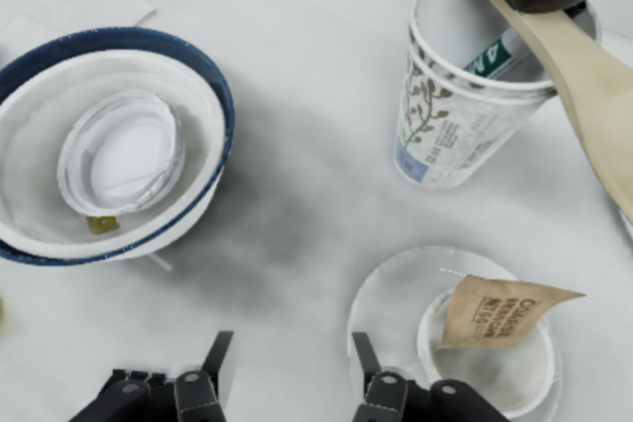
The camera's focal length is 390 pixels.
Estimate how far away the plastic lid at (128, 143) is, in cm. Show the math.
Actual size ≈ 9.2 cm
Endpoints: (69, 204), (166, 106)
Size in pixels = sqrt((166 - 69)^2 + (204 - 106)^2) = 138 px
Distance from the camera = focal length * actual size / size in pixels = 390 * 9.2 / 138 = 26.0 cm
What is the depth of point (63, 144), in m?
0.275
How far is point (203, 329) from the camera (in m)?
0.253
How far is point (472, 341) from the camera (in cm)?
20.3
